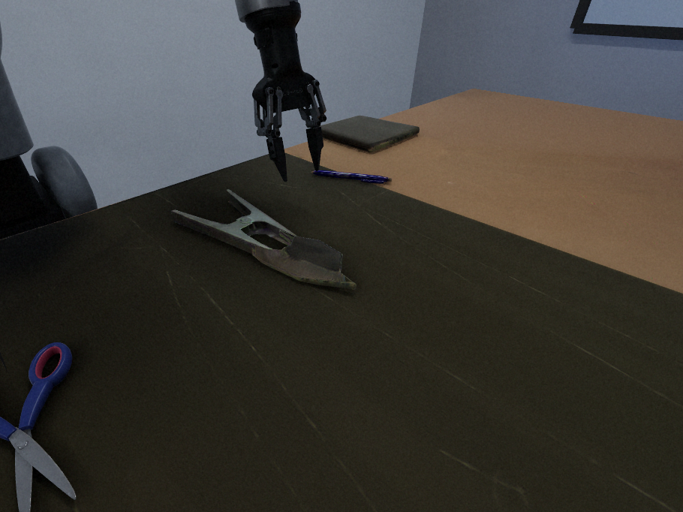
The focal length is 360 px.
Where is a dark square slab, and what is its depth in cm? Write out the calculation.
Location: (376, 134)
Endpoints: (322, 125), (401, 140)
Span in pixels = √((401 - 322)² + (140 - 125)²) = 80 px
Actual span ≈ 19.9 cm
Distance from the camera = focal length × actual span / span in pixels = 360 × 19.9 / 80 = 89.5 cm
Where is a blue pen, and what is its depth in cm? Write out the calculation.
Location: (365, 178)
Endpoints: (312, 173), (391, 180)
Span in pixels = √((391 - 312)² + (180 - 173)²) = 79 px
Actual span ≈ 15.0 cm
Distance from the camera = focal length × actual span / span in pixels = 360 × 15.0 / 79 = 68.4 cm
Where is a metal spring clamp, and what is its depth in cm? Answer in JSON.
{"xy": [317, 263], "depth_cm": 44.2}
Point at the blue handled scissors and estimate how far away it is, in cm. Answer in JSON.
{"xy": [36, 399], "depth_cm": 29.9}
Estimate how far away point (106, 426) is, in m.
0.294
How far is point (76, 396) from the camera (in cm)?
31.6
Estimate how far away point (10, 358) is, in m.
0.348
